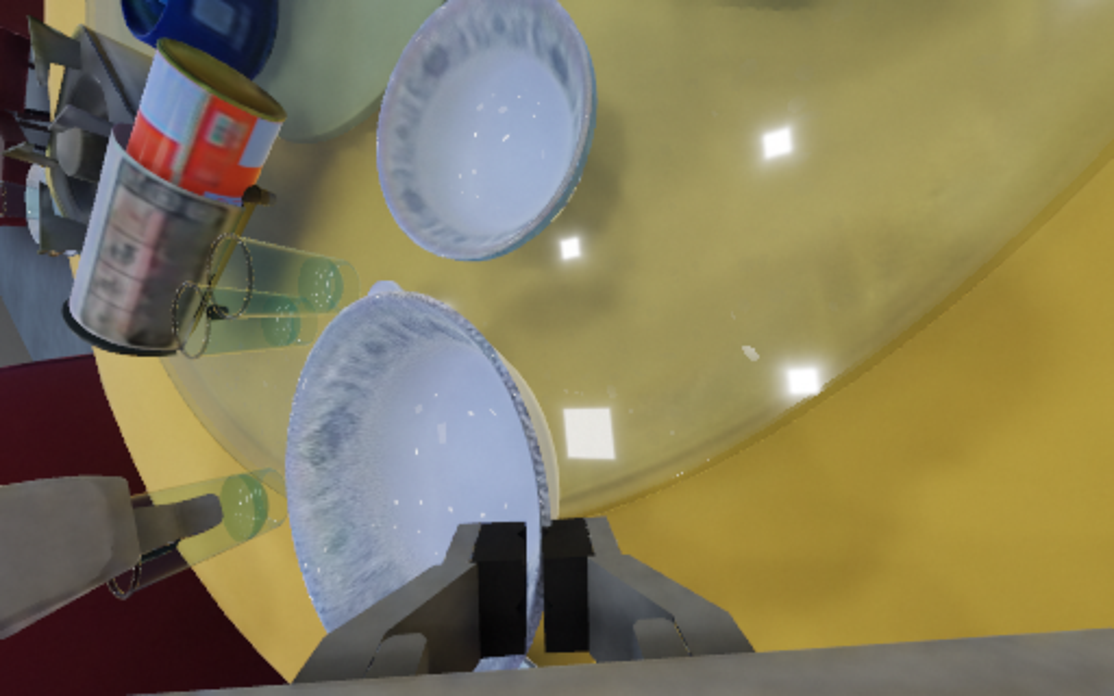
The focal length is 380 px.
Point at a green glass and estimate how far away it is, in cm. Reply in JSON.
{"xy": [260, 292], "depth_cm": 21.7}
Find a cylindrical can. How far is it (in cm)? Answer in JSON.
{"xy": [205, 120], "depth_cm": 24.7}
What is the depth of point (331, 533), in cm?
13.6
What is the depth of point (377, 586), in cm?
13.0
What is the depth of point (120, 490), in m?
0.14
